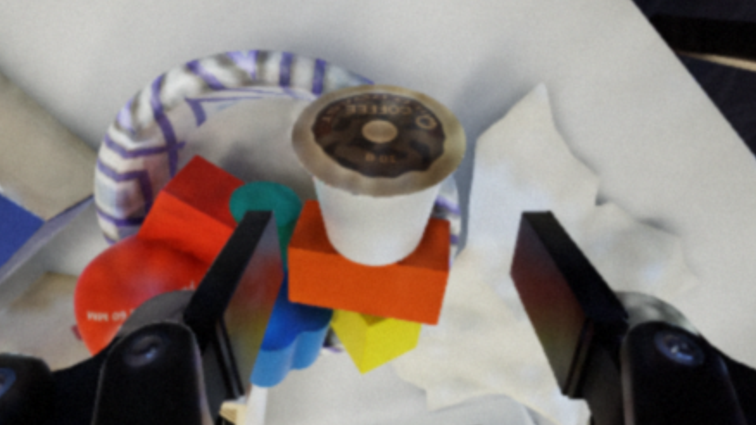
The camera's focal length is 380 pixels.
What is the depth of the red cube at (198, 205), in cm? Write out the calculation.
Actual span ≈ 3.7 cm
Edge pixels: (176, 248), (220, 167)
Span in the image = √((220 - 176)² + (248 - 167)²) = 92 px
Depth = focal length · actual span / span in the image = 380 · 3.7 / 92 = 15.3 cm
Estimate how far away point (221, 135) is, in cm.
17.3
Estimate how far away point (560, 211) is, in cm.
19.0
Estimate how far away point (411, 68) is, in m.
0.164
